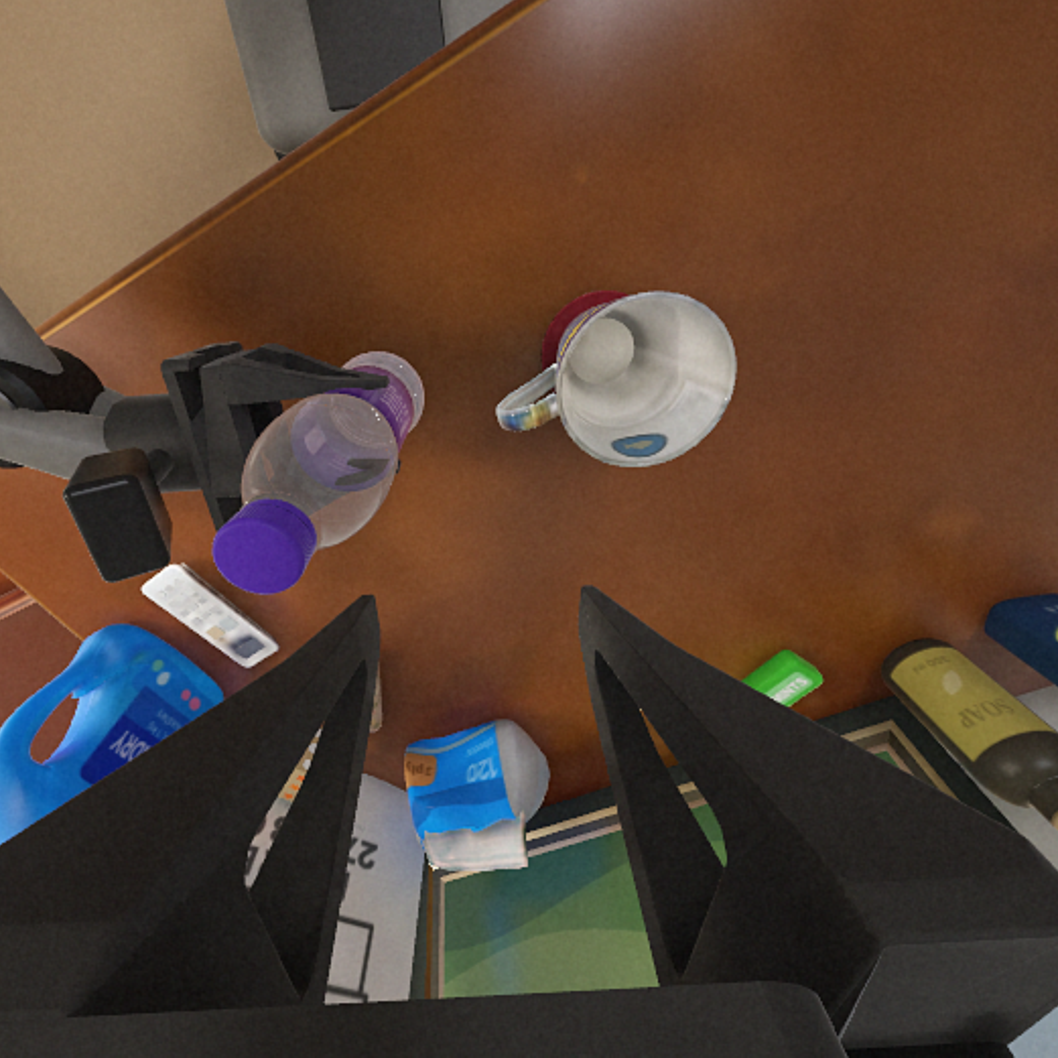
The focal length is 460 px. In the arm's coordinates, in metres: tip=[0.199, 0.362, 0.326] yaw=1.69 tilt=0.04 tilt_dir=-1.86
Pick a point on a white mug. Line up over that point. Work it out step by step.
White mug: at (608, 382)
Going straight down, the gripper lands at: (481, 371)
Error right in the image ≈ 0.095 m
Error up in the image ≈ -0.008 m
Image right, in the arm's axes = (cos(yaw), sin(yaw)) = (cos(1.69), sin(1.69)) = (-0.119, 0.993)
Image up, in the arm's axes = (-sin(yaw), cos(yaw)) = (-0.993, -0.119)
Move = error right × image right + error up × image up = 0.095 × (-0.119, 0.993) + (-0.008) × (-0.993, -0.119) = (-0.003, 0.095) m
Goal = tip + move = (0.199, 0.362) + (-0.003, 0.095) = (0.196, 0.457) m
Length of the move = √((-0.003)² + 0.095²) = 0.095 m
Lined up to begin with (within 0.02 m)? 0.095 ≥ 0.02, so no
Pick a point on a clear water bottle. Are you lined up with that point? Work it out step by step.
Clear water bottle: at (346, 447)
Going straight down, the gripper lands at: (481, 371)
Error right in the image ≈ -0.055 m
Error up in the image ≈ 0.009 m, after correcting for the viewing angle (in raw pixels, the point is below the landing spot)
Image right, in the arm's axes = (cos(yaw), sin(yaw)) = (cos(1.69), sin(1.69)) = (-0.119, 0.993)
Image up, in the arm's axes = (-sin(yaw), cos(yaw)) = (-0.993, -0.119)
Move = error right × image right + error up × image up = -0.055 × (-0.119, 0.993) + 0.009 × (-0.993, -0.119) = (-0.002, -0.056) m
Goal = tip + move = (0.199, 0.362) + (-0.002, -0.056) = (0.197, 0.306) m
Length of the move = √((-0.002)² + (-0.056)²) = 0.056 m
Lined up (within 0.02 m)? 0.056 ≥ 0.02, so no
